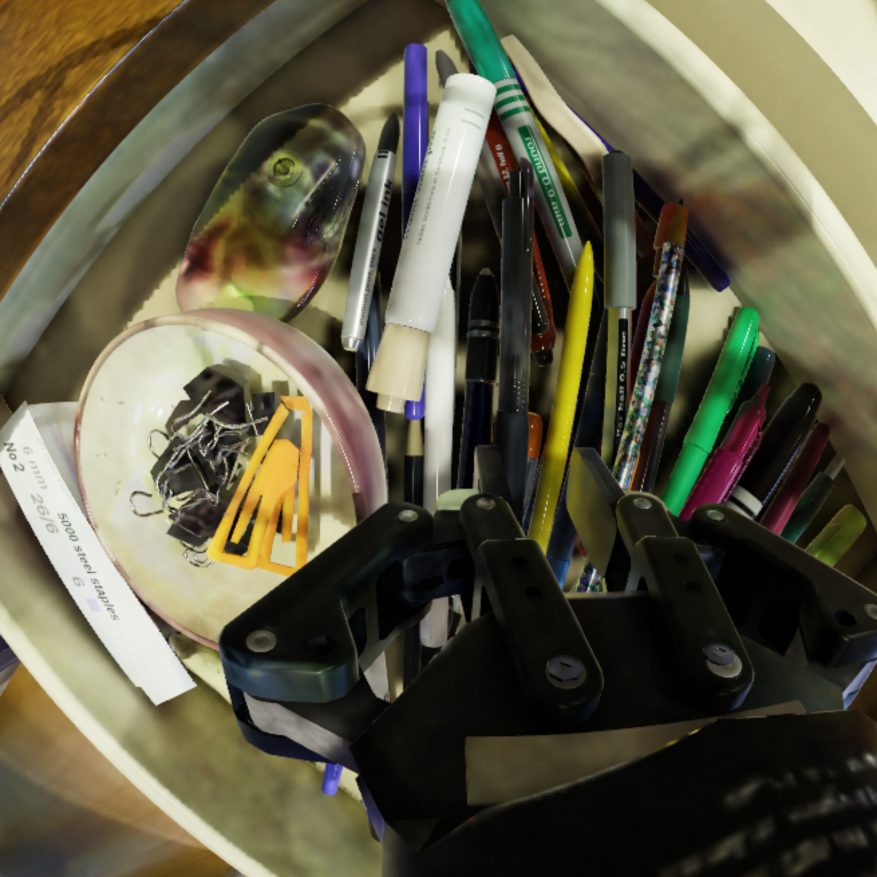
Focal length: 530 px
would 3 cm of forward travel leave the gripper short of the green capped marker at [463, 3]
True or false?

True.

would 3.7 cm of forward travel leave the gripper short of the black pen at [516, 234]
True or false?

False.

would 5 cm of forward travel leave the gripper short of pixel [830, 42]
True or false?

True.

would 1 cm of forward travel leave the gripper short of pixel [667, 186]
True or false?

True.

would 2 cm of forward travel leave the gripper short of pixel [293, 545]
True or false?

False.

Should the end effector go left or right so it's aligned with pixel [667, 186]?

I'm going with right.

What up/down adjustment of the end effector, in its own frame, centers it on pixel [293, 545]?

It's 3.6 cm down.

